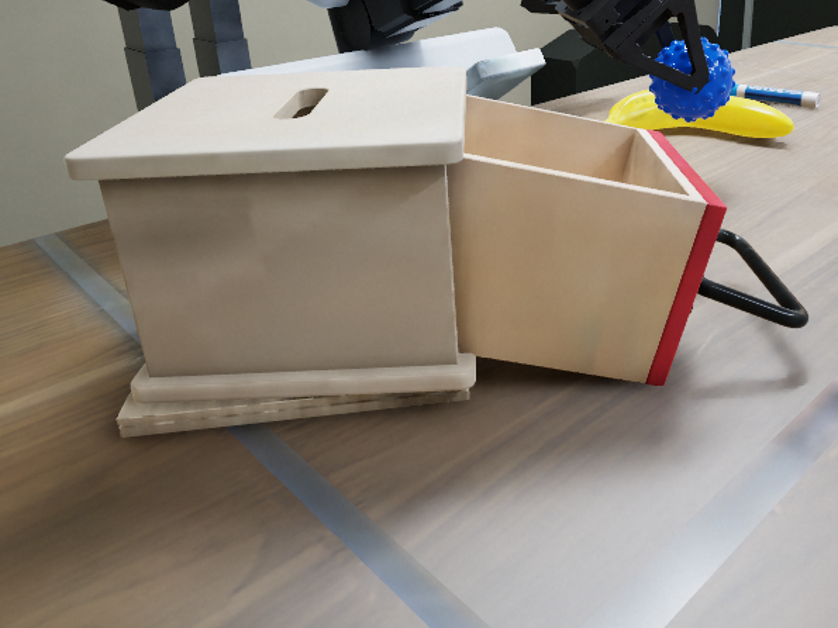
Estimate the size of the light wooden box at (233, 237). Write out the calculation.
Real size: about 13.4 cm
Edges: (114, 242), (450, 228)
Size in the image = sqrt((450 - 114)^2 + (242 - 228)^2) = 336 px
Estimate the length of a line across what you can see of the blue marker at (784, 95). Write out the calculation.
Real size: about 8.7 cm
Edges: (736, 90), (819, 100)
Size in the image = sqrt((819 - 736)^2 + (100 - 90)^2) = 84 px
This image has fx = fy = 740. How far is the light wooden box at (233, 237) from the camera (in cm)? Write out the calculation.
Distance from the camera = focal length * real size / size in the image = 740 * 13.4 / 336 = 29.5 cm
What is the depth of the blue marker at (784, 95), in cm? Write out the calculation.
Distance from the camera = focal length * real size / size in the image = 740 * 8.7 / 84 = 76.6 cm
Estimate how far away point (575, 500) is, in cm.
27.2
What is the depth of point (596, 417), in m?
0.316
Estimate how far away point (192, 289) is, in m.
0.303
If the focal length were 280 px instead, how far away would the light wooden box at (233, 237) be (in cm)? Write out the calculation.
Distance from the camera = focal length * real size / size in the image = 280 * 13.4 / 336 = 11.2 cm
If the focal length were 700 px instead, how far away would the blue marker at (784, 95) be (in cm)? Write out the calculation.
Distance from the camera = focal length * real size / size in the image = 700 * 8.7 / 84 = 72.5 cm
